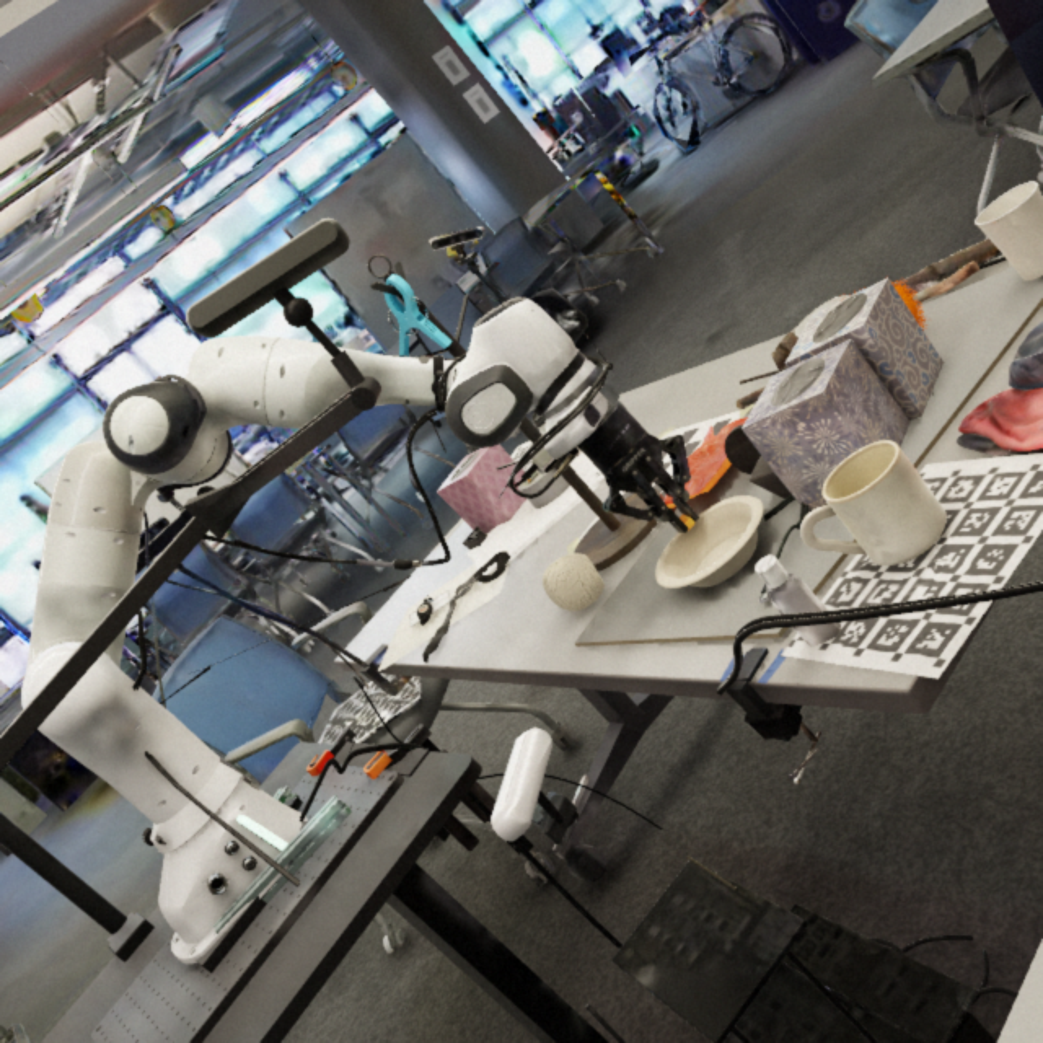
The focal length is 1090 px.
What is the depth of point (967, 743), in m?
1.91
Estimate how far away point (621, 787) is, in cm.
257.7
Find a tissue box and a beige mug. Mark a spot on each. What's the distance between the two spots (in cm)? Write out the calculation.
Tissue box: pixel (903, 374), depth ≈ 124.6 cm
Beige mug: pixel (877, 501), depth ≈ 102.0 cm
Gap across the image ≈ 18.2 cm
Depth gap = 124.6 − 102.0 = 22.6 cm
Distance = √(gap across the image² + depth gap²) = √(18.2² + 22.6²) = 29.0 cm
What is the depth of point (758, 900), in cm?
100.6
